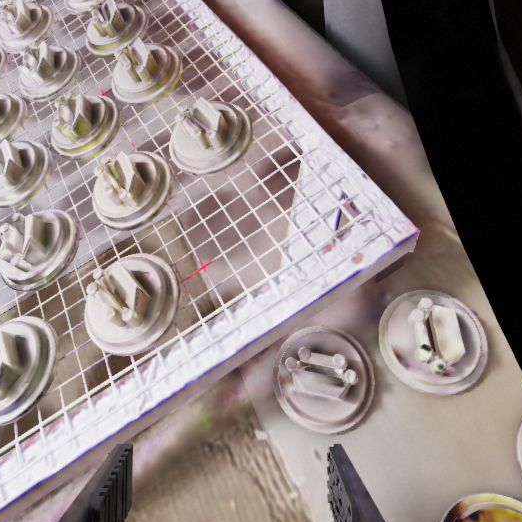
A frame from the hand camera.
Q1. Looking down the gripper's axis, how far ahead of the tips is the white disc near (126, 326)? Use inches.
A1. Along the tool axis, the white disc near (126, 326) sits beyond the tool tip by 3.2 inches.

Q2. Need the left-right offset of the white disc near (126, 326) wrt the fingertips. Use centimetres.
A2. Seen from the wrist camera, the white disc near (126, 326) is offset from the fingertips by 6.6 centimetres to the left.

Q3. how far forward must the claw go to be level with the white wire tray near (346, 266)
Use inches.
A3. Along where the gripper points, the separation between its tips and the white wire tray near (346, 266) is 3.0 inches.

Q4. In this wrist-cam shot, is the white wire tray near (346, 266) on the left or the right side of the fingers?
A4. In this image, the white wire tray near (346, 266) sits on the gripper's right.

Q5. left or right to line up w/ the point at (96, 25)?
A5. To bring the tool in line with the point at (96, 25), nudge it left.

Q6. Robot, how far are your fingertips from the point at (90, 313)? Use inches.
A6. The point at (90, 313) is located 5.5 inches from the end effector's fingertips.

